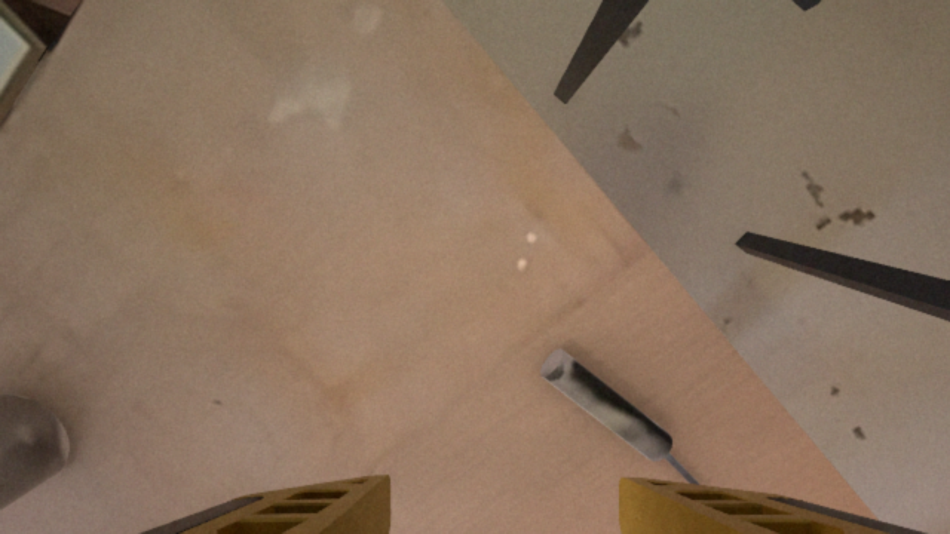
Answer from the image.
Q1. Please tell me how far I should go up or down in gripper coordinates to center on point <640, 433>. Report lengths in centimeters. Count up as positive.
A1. -6.5

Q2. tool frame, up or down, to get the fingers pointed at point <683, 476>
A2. down

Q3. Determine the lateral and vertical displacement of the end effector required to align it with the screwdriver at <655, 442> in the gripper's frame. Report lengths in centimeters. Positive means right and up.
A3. (+13.2, -7.3)

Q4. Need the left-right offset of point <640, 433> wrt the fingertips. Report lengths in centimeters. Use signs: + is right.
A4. +12.0

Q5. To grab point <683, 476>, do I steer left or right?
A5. right

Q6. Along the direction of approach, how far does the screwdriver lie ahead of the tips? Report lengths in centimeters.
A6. 19.6

